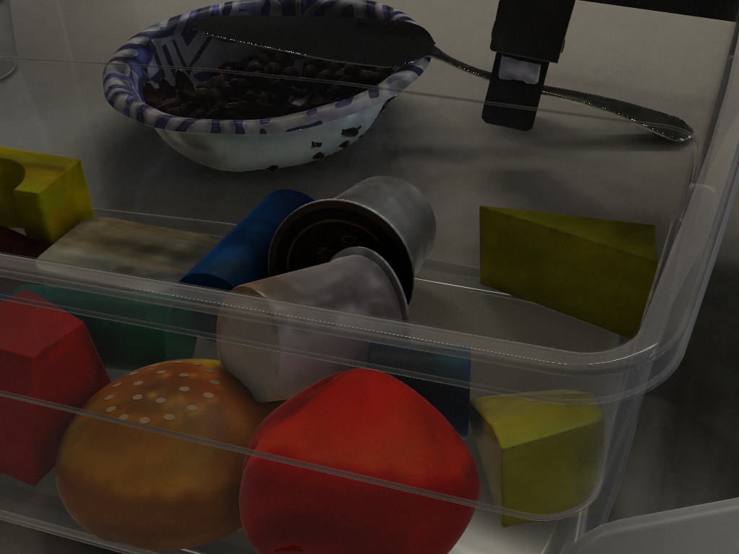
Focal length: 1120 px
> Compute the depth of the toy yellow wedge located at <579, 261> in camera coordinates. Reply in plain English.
14.6 in.
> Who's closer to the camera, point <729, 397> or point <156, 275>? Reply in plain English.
Point <729, 397> is closer to the camera.
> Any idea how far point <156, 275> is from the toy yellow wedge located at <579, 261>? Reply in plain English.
5.9 in or so.
